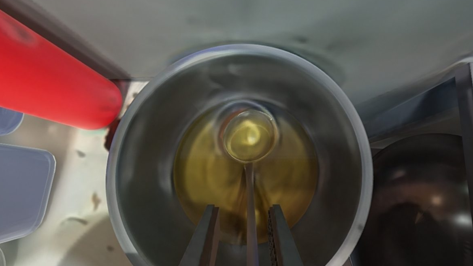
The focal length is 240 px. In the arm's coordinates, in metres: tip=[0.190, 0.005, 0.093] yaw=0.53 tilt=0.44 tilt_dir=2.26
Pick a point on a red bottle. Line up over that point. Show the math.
Red bottle: pixel (24, 81)
Spot straight below the gripper: (248, 212)
Gap right in the image ≈ -0.147 m
Gap up in the image ≈ 0.090 m
Image right, in the arm's axes = (cos(yaw), sin(yaw)) = (cos(0.53), sin(0.53)) = (0.863, 0.506)
Image up, in the arm's axes = (-sin(yaw), cos(yaw)) = (-0.506, 0.863)
Move = gap right · image right + gap up · image up = -0.147 · (0.863, 0.506) + 0.090 · (-0.506, 0.863) = (-0.172, 0.003) m
Goal = tip + move = (0.190, 0.005) + (-0.172, 0.003) = (0.018, 0.008) m
Distance to move = √((-0.172)² + 0.003²) = 0.172 m
Lined up before moving (within 0.02 m)? 0.172 ≥ 0.02, so no
